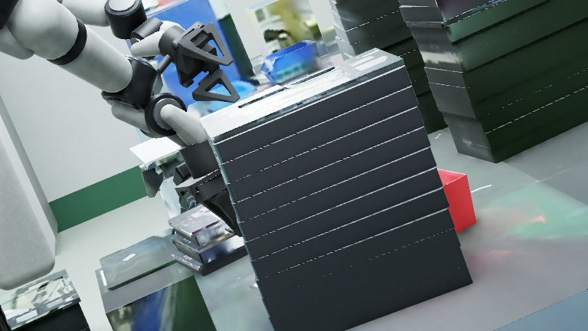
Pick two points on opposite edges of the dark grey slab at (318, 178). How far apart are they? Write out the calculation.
Real size: about 24.7 cm
Opposite edges: (234, 209), (428, 139)
Size in the image = sqrt((428 - 234)^2 + (209 - 139)^2) = 206 px
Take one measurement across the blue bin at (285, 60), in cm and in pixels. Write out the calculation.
Real size: about 14.7 cm
Opposite edges: (264, 75), (318, 52)
Size in the image = sqrt((318 - 264)^2 + (75 - 52)^2) = 59 px
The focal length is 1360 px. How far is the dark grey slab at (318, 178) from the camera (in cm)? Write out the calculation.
Distance = focal length * real size / size in the image = 1360 * 24.7 / 206 = 163.1 cm
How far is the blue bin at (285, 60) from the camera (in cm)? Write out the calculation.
Distance = focal length * real size / size in the image = 1360 * 14.7 / 59 = 338.8 cm
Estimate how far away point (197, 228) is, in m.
2.093
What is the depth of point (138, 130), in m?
3.614
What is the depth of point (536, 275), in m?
1.591
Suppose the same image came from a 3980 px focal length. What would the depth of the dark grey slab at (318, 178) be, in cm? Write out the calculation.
Distance = focal length * real size / size in the image = 3980 * 24.7 / 206 = 477.2 cm
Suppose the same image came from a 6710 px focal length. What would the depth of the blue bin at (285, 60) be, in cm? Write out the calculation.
Distance = focal length * real size / size in the image = 6710 * 14.7 / 59 = 1671.8 cm
